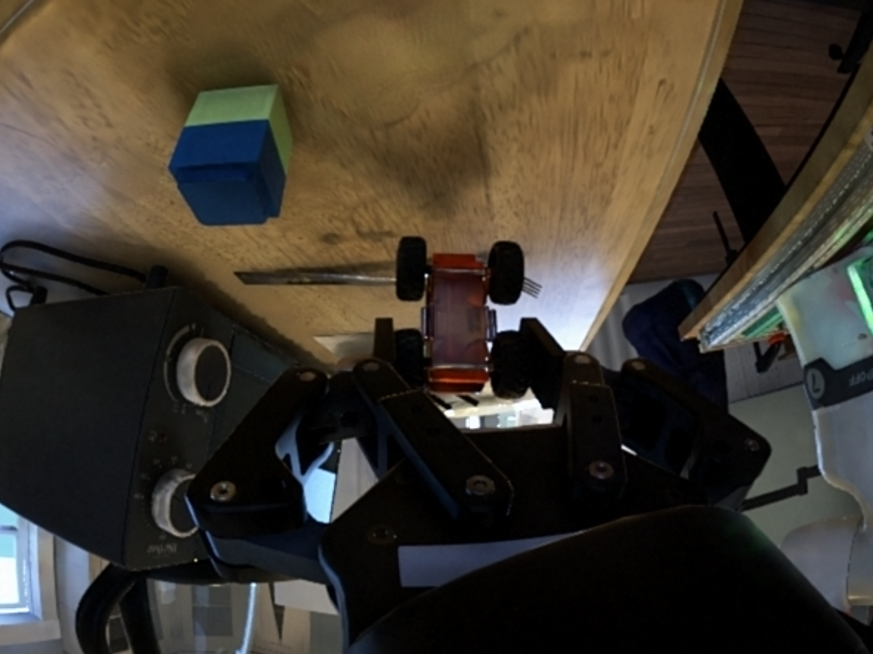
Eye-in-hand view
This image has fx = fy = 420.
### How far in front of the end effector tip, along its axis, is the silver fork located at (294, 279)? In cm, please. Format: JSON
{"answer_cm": 10.9}

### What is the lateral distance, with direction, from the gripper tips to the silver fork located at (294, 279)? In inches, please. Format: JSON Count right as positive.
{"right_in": -3.5}

